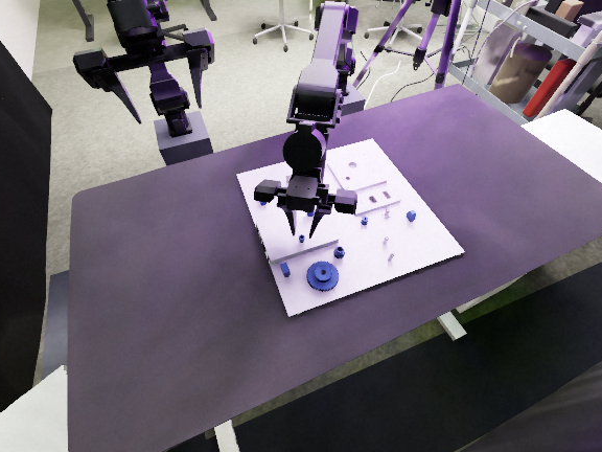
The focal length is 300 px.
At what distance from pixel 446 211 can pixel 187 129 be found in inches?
28.00

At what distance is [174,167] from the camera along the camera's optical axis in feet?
2.509

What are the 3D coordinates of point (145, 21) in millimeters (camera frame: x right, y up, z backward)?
(-191, 251, -362)

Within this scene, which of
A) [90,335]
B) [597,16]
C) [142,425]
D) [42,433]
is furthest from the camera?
[597,16]

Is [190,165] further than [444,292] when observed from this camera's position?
Yes

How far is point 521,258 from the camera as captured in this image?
24.55 inches

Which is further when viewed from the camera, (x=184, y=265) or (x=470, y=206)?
(x=470, y=206)

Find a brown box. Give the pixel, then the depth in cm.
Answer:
[566, 12], 128.1 cm

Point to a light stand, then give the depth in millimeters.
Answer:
(439,9), 962 millimeters

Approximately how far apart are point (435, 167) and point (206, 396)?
712 mm

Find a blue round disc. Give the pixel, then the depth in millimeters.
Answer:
(323, 275), 565 millimeters

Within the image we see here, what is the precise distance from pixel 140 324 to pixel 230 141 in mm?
1799

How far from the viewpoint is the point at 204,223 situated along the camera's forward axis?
66.4cm

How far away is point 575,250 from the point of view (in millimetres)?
1648

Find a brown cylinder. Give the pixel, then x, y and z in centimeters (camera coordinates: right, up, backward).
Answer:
(526,67), at (107.6, 75.8, -147.0)

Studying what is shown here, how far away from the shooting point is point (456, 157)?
2.618 feet

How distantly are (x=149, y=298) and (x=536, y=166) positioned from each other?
0.956 m

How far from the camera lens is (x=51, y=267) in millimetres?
1539

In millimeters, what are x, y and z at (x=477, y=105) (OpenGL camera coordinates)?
(538, 370, -935)

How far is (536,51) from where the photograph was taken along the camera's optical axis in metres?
1.487

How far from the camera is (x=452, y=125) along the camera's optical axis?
0.877m
